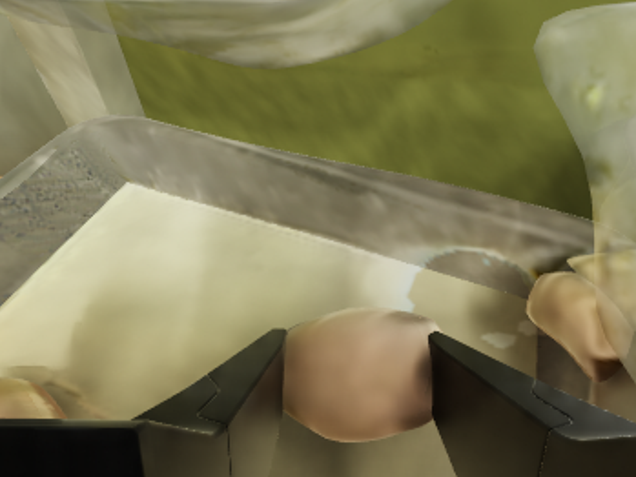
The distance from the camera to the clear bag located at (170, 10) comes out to 12.6 cm.
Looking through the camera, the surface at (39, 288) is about 15.4 cm away.
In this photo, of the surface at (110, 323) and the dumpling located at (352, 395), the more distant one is the surface at (110, 323).
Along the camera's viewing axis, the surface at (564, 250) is 14.6 cm out.
